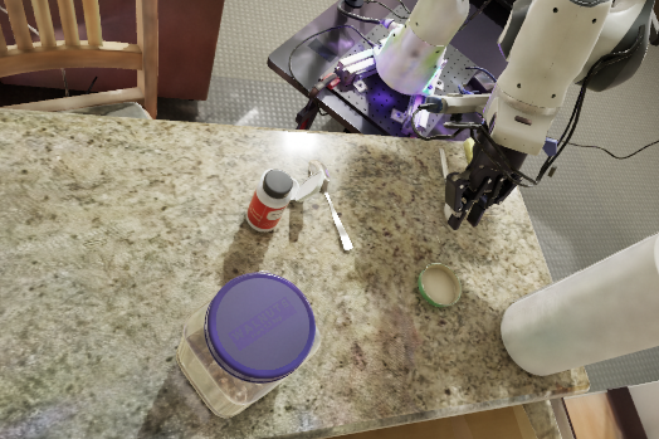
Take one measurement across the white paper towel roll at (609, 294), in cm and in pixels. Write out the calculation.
Actual size ≈ 12.9 cm
Edge pixels: (600, 260), (625, 354)
Size in pixels = sqrt((625 - 600)^2 + (354 - 260)^2) = 97 px
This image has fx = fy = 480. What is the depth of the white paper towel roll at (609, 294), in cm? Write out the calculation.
Distance from the camera = focal length * actual size / size in pixels = 480 * 12.9 / 97 = 63.8 cm
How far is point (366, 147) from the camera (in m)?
0.870
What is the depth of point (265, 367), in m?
0.475
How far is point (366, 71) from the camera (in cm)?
123.0
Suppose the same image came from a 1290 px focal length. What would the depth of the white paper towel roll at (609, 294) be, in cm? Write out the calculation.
Distance from the camera = focal length * actual size / size in pixels = 1290 * 12.9 / 97 = 171.6 cm
